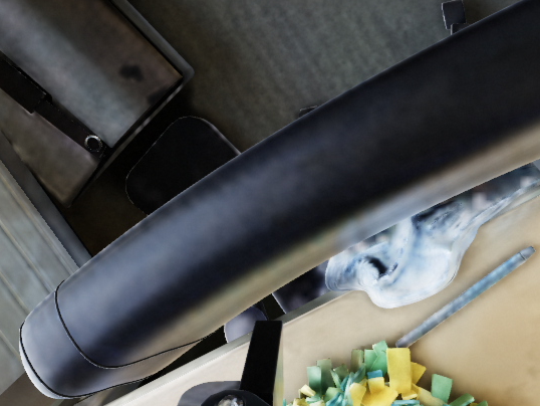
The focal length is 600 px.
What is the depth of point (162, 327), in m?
0.386
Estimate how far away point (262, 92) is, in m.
1.257
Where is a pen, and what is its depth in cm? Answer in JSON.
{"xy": [466, 297], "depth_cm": 49.9}
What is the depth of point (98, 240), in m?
1.408
